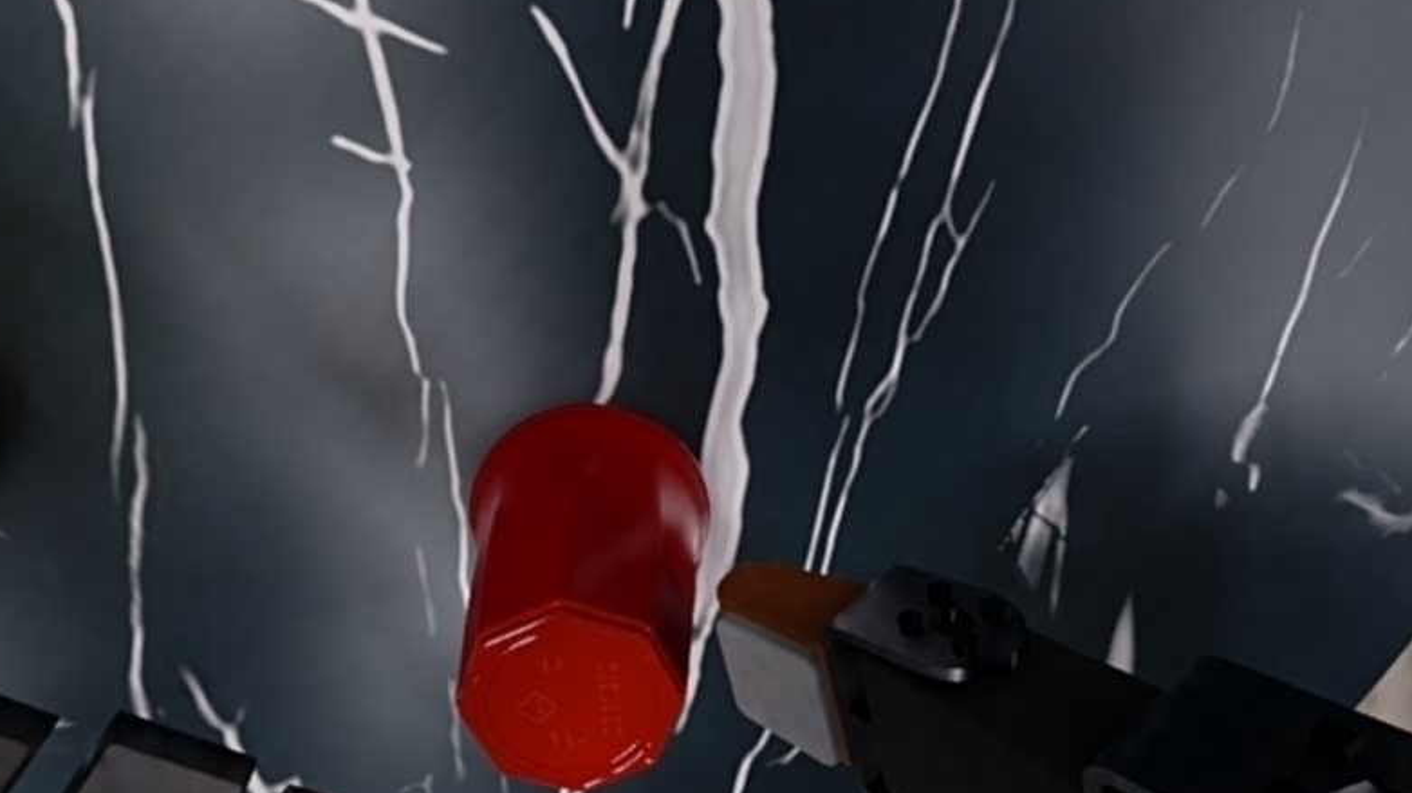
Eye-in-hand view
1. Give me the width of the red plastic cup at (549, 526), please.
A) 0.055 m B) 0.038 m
A
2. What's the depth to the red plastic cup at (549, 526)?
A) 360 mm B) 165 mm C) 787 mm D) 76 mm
B
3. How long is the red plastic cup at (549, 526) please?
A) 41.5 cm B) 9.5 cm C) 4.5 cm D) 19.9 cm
B
